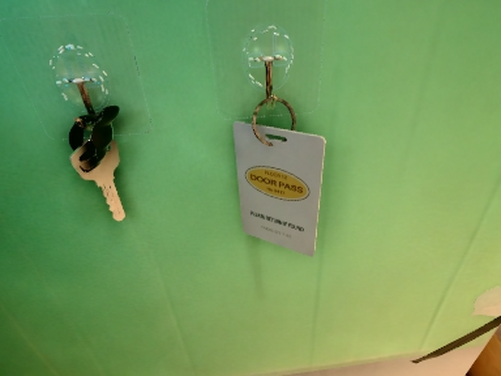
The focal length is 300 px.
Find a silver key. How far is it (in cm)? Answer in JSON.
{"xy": [101, 170], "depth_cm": 17.0}
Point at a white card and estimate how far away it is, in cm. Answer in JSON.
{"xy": [273, 195], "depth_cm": 18.5}
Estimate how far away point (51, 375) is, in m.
0.30
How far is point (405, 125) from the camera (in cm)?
18.5
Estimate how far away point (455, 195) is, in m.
0.22
